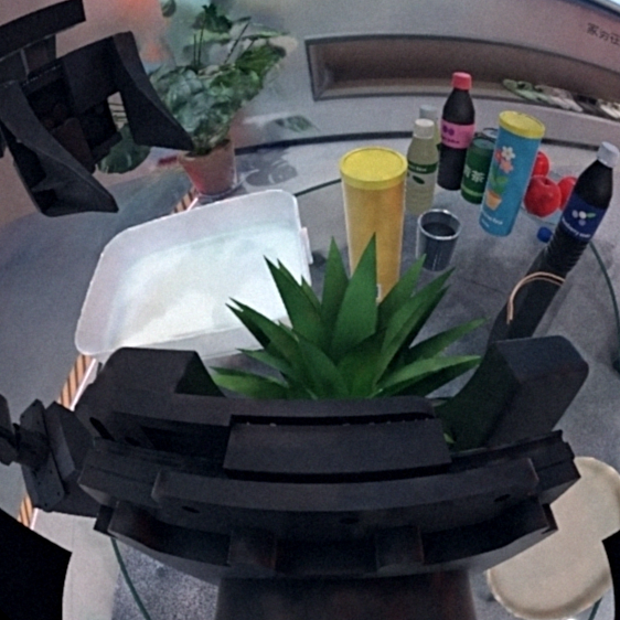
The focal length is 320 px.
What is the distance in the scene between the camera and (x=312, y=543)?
0.039 m

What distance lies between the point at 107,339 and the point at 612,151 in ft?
2.520

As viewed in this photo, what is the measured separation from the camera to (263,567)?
3.3 centimetres

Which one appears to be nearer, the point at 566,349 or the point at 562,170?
the point at 566,349

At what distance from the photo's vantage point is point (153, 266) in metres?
0.546

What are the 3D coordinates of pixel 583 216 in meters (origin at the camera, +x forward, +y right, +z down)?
(0.305, 0.367, -0.118)

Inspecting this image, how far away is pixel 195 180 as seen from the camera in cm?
123.7

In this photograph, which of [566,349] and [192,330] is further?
[192,330]

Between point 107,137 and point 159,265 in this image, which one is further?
point 159,265

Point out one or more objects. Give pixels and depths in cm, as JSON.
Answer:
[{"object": "blue tea caddy", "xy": [513, 150], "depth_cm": 33.1}, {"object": "potted plant", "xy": [180, 89], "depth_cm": 64.3}, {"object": "pineapple", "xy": [373, 349], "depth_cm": 8.5}]

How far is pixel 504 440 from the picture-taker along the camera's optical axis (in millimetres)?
55

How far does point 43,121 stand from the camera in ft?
0.473

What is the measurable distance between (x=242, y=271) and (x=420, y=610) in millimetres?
495

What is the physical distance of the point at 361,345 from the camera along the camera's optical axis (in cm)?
8.1

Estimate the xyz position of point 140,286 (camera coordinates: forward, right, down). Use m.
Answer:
(0.523, -0.307, -0.038)

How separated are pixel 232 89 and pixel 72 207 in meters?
0.946

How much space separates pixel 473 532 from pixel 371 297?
0.255ft

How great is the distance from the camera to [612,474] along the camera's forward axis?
215 millimetres
